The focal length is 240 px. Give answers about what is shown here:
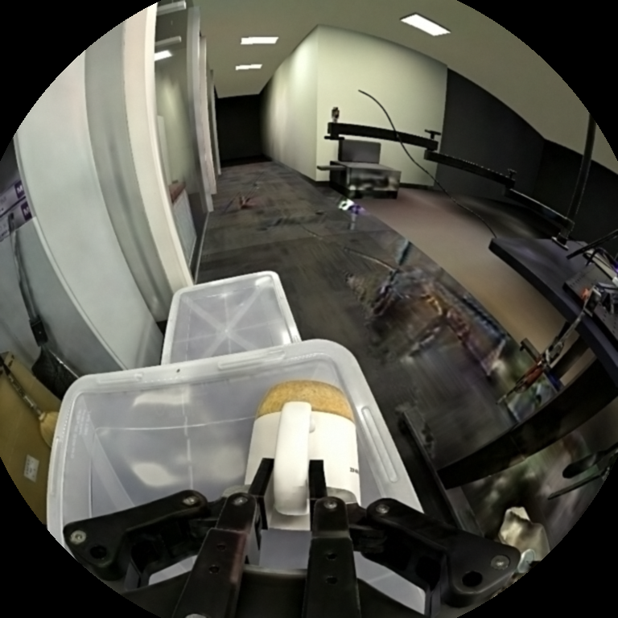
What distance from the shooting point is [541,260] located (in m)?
0.263

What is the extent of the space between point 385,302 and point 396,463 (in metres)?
1.196

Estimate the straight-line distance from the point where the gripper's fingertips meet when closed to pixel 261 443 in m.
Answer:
0.044

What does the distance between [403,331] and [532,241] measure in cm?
85.8

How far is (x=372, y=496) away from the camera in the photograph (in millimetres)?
168

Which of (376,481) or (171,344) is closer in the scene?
(376,481)

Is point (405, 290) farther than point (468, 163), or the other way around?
point (405, 290)

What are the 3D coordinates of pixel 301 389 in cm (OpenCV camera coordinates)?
(-0.6, 6.1, 17.3)

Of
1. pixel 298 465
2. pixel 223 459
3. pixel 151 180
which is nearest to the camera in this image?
pixel 298 465

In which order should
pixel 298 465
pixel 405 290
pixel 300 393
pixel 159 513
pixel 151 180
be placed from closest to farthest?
pixel 159 513 → pixel 298 465 → pixel 300 393 → pixel 151 180 → pixel 405 290

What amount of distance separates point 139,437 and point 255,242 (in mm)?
1820

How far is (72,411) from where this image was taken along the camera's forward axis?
7.65 inches

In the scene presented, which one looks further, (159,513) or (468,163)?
(468,163)

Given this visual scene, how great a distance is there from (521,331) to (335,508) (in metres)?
1.759

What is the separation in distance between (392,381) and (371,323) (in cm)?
34.8

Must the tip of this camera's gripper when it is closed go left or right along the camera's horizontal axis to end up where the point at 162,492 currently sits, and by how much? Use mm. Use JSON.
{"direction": "left", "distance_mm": 146}

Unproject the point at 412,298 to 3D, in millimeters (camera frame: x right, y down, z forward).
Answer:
(629, -61, 1342)

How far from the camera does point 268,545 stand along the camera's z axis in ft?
0.437

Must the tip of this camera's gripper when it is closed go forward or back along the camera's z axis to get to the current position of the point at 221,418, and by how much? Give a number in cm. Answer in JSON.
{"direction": "forward", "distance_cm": 12.6}

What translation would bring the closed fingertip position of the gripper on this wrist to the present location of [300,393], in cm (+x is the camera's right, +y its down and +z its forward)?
(0.3, -2.8, 6.1)

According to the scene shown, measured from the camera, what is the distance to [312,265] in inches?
62.90

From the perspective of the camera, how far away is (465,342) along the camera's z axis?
1.079 m

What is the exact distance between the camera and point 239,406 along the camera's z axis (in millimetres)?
244

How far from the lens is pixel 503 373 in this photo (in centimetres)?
90.9

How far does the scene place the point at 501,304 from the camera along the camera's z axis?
51.86 inches

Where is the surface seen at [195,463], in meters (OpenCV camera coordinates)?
(-0.121, 0.165, 0.193)

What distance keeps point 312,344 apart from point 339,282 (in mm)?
1192
